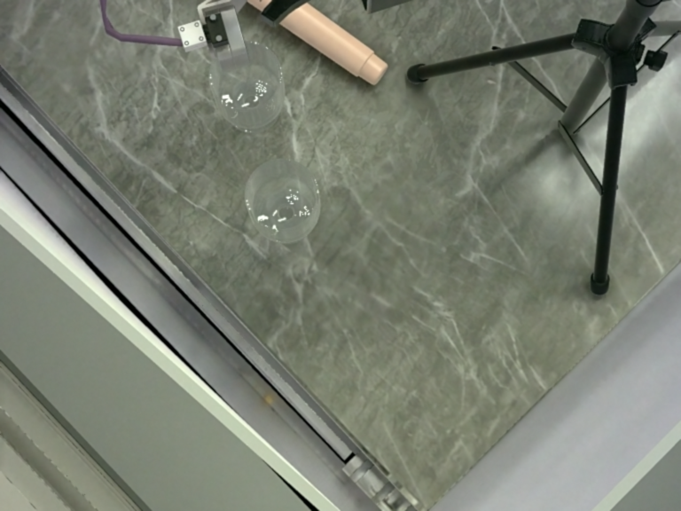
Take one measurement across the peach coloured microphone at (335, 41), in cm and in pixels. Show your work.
Real size ≈ 3.0 cm
Opposite edges: (326, 55), (344, 30)
Apparent size = √((344 - 326)² + (55 - 30)²) = 31 px
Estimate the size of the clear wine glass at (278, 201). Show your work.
Real size ≈ 6.7 cm
Opposite edges: (245, 201), (320, 201)
Apparent size = 320 - 245 = 75 px
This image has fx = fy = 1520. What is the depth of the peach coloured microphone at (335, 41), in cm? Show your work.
Depth = focal length · real size / apparent size = 1520 · 3.0 / 31 = 147.1 cm
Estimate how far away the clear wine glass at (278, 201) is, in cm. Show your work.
Depth = focal length · real size / apparent size = 1520 · 6.7 / 75 = 135.8 cm
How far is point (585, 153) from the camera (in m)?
1.50
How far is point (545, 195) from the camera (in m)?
1.50
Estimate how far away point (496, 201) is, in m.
1.50
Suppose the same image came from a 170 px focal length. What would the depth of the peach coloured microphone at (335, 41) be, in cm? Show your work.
Depth = focal length · real size / apparent size = 170 · 3.0 / 31 = 16.5 cm
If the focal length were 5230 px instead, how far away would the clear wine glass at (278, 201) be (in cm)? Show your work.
Depth = focal length · real size / apparent size = 5230 · 6.7 / 75 = 467.2 cm
